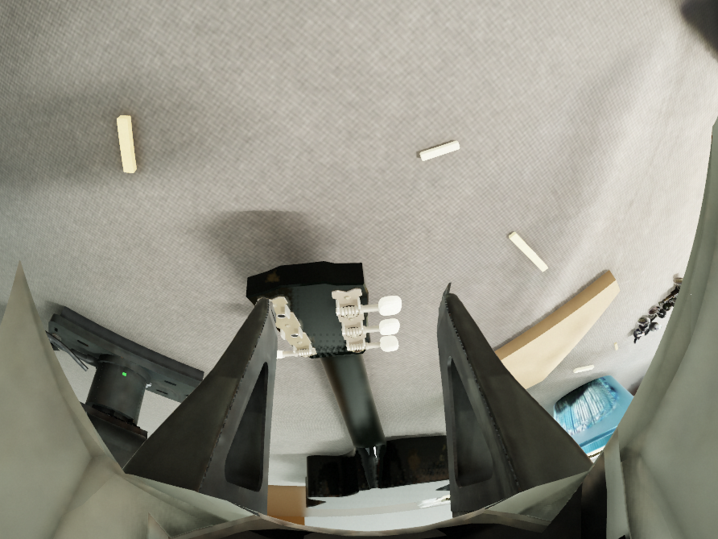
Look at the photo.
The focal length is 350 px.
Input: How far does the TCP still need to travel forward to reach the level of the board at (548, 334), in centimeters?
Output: The board at (548, 334): 10.0 cm.
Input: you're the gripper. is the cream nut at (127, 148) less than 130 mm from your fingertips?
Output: no
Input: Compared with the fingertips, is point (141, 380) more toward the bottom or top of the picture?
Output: Point (141, 380) is closer to the bottom edge than the fingertips.
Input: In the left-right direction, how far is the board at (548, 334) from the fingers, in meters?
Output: My estimate is 0.211 m right.
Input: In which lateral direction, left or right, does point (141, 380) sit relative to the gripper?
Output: It's left for point (141, 380).
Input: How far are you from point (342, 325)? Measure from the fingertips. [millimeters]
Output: About 125 mm.
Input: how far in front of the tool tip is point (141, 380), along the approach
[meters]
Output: 0.042 m from the fingertips.
